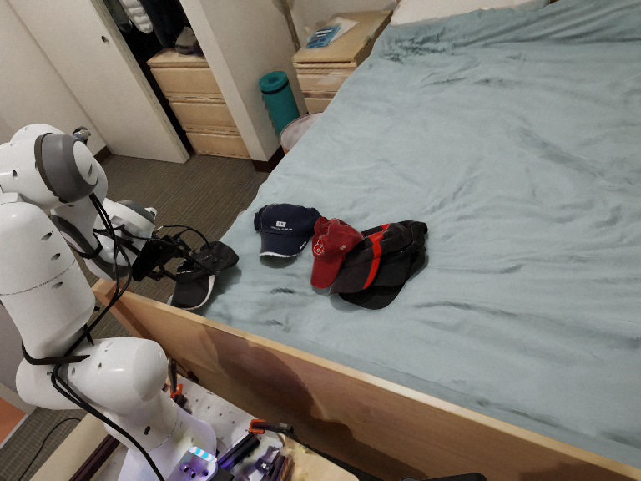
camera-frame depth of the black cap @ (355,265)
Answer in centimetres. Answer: About 124 cm
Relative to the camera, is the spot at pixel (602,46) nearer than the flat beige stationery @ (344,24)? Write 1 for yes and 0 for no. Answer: 1
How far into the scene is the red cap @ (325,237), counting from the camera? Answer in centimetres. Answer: About 125 cm
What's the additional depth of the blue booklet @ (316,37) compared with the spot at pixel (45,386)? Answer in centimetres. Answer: About 194 cm
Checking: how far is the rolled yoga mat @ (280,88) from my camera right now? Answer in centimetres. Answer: About 277 cm
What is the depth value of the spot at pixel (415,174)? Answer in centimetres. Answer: About 155 cm
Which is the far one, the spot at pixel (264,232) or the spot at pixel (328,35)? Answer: The spot at pixel (328,35)
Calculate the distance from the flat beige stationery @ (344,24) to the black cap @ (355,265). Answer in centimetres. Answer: About 196 cm
